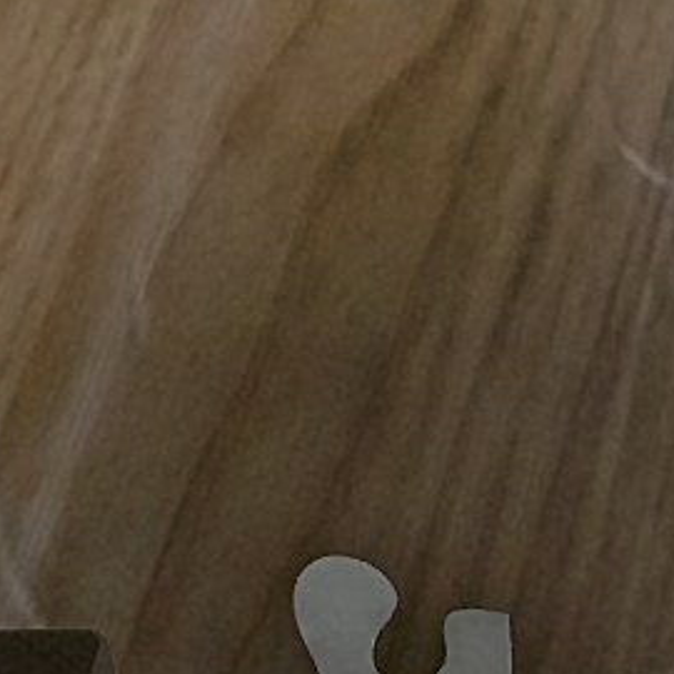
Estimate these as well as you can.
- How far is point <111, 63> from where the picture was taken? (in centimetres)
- About 19.5 cm.
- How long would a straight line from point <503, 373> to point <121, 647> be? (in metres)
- ~0.061 m
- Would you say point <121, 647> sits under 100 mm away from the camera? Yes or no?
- no
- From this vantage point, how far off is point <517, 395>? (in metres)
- I'd say 0.176 m.
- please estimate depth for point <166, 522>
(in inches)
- 6.8 in, roughly.
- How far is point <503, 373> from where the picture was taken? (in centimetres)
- Somewhere near 17.7 cm.
